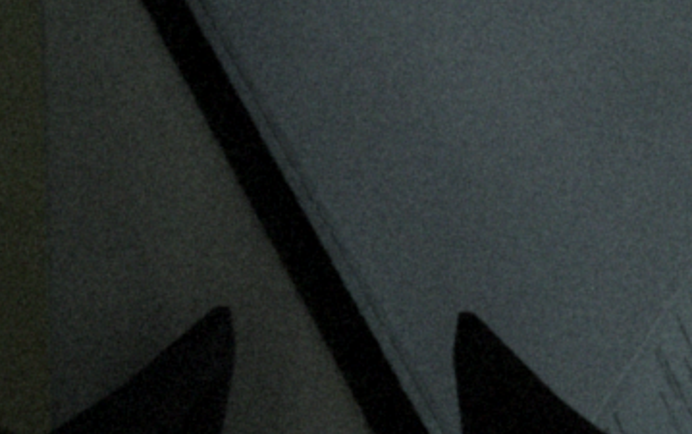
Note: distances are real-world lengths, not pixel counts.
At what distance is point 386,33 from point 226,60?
59 millimetres

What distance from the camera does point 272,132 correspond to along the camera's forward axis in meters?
0.14

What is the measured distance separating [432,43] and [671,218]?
0.468ft

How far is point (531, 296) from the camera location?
17.2 centimetres

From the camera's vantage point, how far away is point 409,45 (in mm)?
167

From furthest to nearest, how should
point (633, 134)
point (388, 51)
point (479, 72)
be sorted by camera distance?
point (633, 134) > point (479, 72) > point (388, 51)

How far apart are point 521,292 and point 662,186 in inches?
4.36

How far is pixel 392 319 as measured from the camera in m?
0.14

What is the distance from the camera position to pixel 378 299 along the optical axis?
0.467 feet

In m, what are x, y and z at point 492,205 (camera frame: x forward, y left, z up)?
(0.172, -0.051, 0.005)

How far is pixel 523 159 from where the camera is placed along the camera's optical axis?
0.18 meters

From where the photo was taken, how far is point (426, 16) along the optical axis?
174 mm

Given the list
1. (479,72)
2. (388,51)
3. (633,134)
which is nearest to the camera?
(388,51)

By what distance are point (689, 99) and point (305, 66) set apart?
0.745 ft

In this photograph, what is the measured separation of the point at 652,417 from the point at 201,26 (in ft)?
0.74

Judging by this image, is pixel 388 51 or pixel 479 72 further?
pixel 479 72

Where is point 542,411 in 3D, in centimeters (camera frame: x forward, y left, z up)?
(7.1, -2.7, -2.7)

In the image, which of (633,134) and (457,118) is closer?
(457,118)

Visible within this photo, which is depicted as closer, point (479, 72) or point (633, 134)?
point (479, 72)

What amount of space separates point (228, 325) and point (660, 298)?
18.6cm

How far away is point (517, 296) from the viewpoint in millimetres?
169

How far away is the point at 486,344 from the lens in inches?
3.57

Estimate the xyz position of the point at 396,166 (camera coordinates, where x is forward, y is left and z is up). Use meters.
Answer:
(0.154, -0.016, 0.017)
